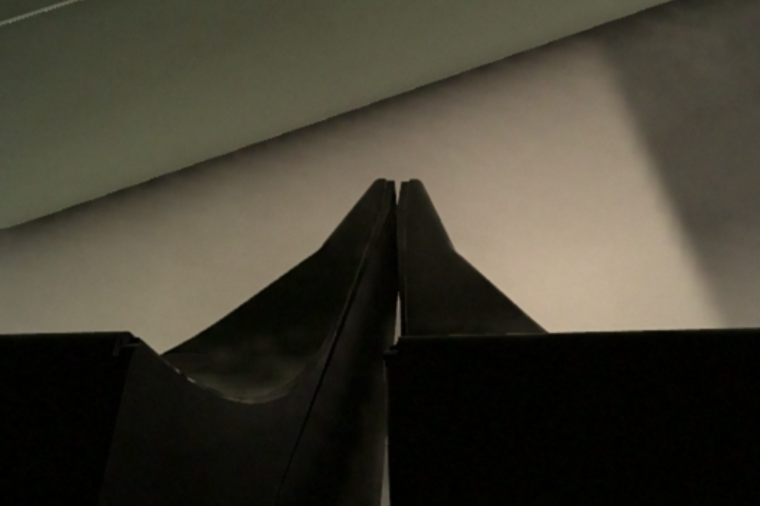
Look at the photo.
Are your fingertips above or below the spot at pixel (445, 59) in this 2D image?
below
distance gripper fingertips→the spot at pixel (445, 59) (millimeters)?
approximately 55 mm
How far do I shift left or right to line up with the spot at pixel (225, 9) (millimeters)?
23 mm left
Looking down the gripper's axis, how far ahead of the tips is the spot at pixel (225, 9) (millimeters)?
approximately 16 mm
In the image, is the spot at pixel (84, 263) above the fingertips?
no
